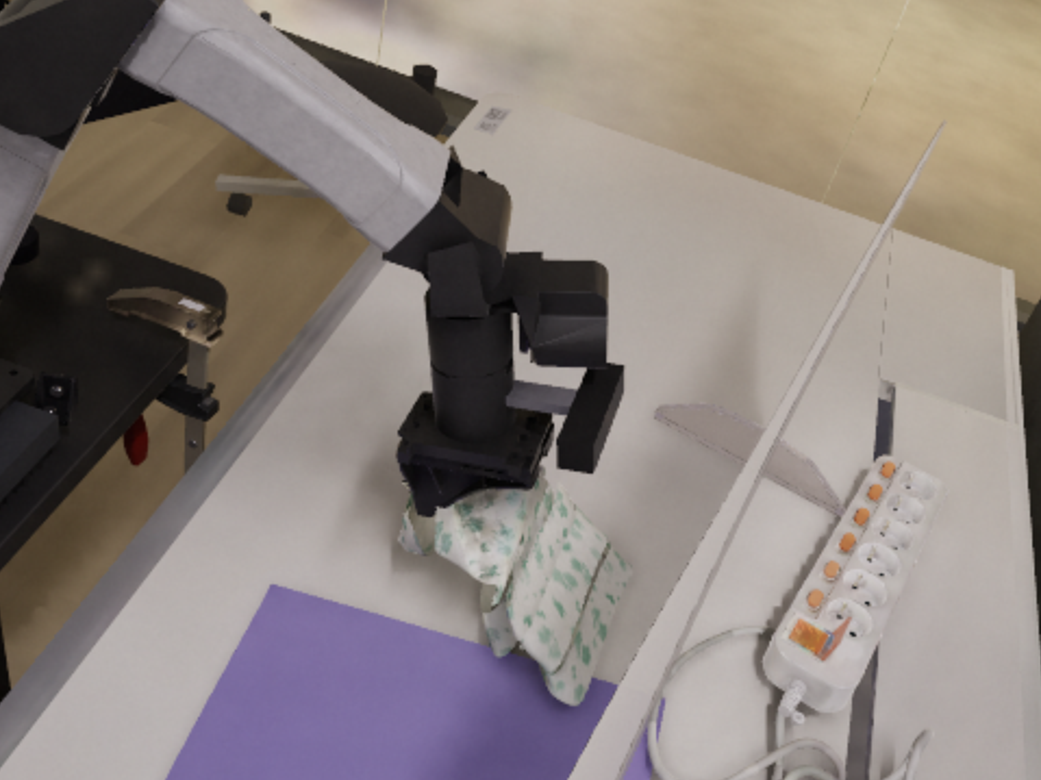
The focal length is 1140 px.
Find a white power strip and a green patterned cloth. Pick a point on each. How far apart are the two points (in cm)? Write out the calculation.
White power strip: at (824, 639), depth ≈ 91.7 cm
Green patterned cloth: at (540, 602), depth ≈ 86.4 cm
Gap across the image ≈ 23.0 cm
Depth gap = 91.7 - 86.4 = 5.3 cm
Distance = √(gap across the image² + depth gap²) = √(23.0² + 5.3²) = 23.6 cm
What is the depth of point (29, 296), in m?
1.044
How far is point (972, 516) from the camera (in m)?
1.150
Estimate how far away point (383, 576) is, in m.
0.921
